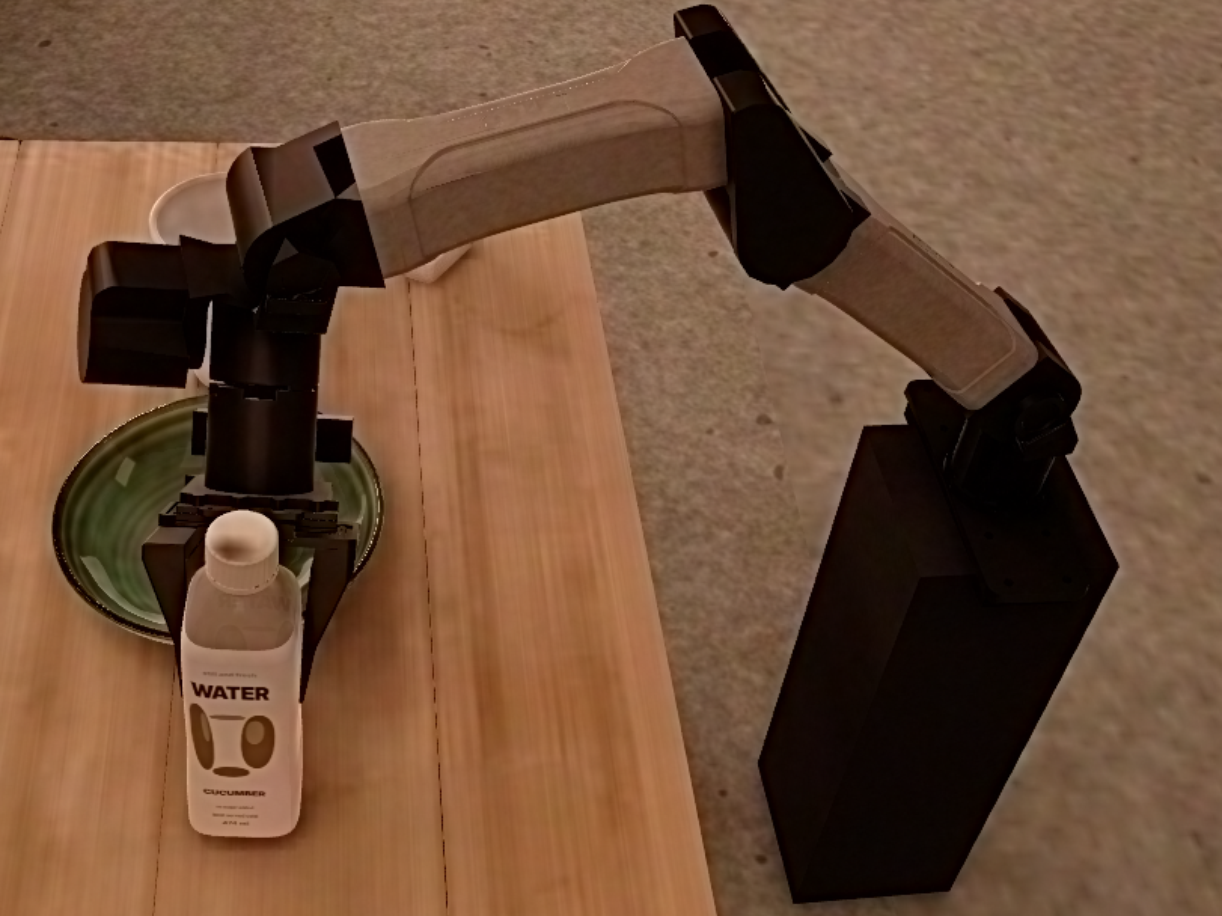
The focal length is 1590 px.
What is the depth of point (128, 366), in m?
0.787
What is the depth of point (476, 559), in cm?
102.7
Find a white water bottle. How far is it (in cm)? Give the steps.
Location: (232, 743)
Edges: (184, 701), (298, 701)
Size in the image = 298 − 184 = 114 px
True size ≈ 5.5 cm
Depth = focal length × true size / size in the image = 1590 × 5.5 / 114 = 76.7 cm
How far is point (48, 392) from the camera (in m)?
1.103
